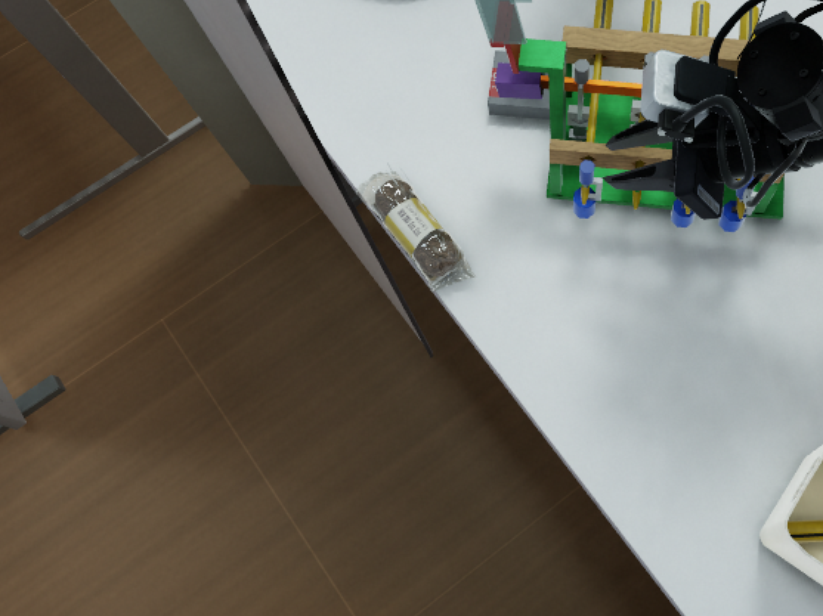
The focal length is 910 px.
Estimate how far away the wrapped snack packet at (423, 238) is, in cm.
86.3
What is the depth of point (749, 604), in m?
0.741
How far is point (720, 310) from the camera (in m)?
0.823
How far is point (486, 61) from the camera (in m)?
0.916
